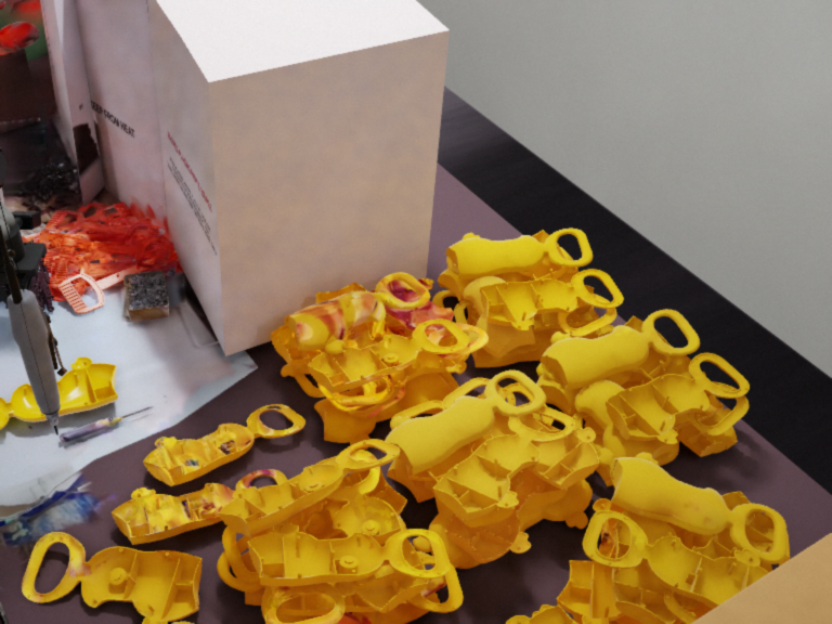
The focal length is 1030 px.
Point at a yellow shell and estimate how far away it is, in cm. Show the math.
Pixel: (205, 452)
Edges: (146, 467), (305, 420)
Apparent span = √((305 − 146)² + (467 − 420)²) = 166 px
Real span ≈ 22.6 cm
Distance from the camera = focal length × real span ÷ apparent span = 1030 × 22.6 ÷ 166 = 140.2 cm
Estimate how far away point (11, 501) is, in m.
1.345
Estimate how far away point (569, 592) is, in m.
1.221
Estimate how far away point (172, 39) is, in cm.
140.1
